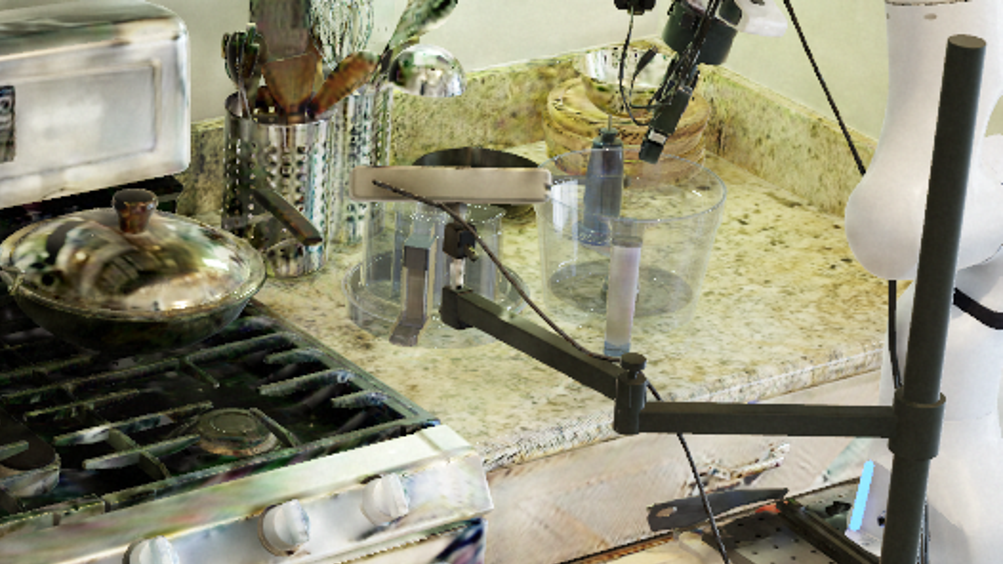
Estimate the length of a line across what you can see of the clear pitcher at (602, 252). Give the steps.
Physical size: about 18.1 cm
Edges: (540, 252), (711, 252)
Size in pixels = 711 - 540 = 171 px
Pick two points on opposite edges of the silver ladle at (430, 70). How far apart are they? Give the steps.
Physical size: about 8.0 cm
Edges: (388, 70), (463, 70)
Size in pixels = 463 - 388 = 75 px
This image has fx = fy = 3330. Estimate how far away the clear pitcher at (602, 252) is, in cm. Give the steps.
Depth = focal length * physical size / size in pixels = 3330 * 18.1 / 171 = 352.5 cm
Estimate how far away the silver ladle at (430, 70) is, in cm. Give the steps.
Depth = focal length * physical size / size in pixels = 3330 * 8.0 / 75 = 355.2 cm
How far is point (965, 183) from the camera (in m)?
2.702
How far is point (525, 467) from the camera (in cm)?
332.7
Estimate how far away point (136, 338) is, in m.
3.277
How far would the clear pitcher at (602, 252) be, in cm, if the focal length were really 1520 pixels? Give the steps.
Depth = focal length * physical size / size in pixels = 1520 * 18.1 / 171 = 160.9 cm
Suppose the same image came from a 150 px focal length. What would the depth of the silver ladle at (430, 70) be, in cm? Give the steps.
Depth = focal length * physical size / size in pixels = 150 * 8.0 / 75 = 16.0 cm
